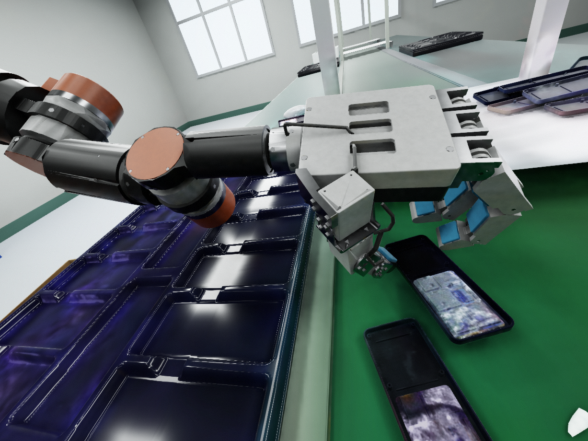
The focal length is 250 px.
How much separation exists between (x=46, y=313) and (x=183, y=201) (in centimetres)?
26.4

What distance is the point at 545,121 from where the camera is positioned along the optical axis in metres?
0.395

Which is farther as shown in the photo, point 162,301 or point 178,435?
point 162,301

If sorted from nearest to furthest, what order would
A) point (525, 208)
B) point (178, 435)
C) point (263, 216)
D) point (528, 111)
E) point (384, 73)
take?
point (178, 435) → point (525, 208) → point (263, 216) → point (528, 111) → point (384, 73)

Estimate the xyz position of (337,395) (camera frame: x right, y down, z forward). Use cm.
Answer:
(3.6, 14.5, 21.0)

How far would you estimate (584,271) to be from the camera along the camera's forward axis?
0.246 meters

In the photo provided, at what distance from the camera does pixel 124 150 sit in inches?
11.67

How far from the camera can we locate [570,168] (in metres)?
0.374

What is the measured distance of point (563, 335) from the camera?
0.208 m

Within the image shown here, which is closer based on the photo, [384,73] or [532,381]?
[532,381]

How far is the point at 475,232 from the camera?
24.6 centimetres

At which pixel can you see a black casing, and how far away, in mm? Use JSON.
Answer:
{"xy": [418, 251], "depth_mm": 292}

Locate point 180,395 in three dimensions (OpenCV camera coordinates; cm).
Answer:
(-9.4, 14.5, 20.7)

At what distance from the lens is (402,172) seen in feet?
0.583

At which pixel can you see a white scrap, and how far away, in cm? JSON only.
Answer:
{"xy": [577, 426], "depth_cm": 16.3}

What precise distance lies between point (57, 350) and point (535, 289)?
487mm

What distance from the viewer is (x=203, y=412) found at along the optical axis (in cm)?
19.2

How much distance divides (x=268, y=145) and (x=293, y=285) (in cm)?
14.0

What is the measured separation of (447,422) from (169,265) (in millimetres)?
347

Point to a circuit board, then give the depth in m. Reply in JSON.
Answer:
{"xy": [446, 301], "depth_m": 0.232}
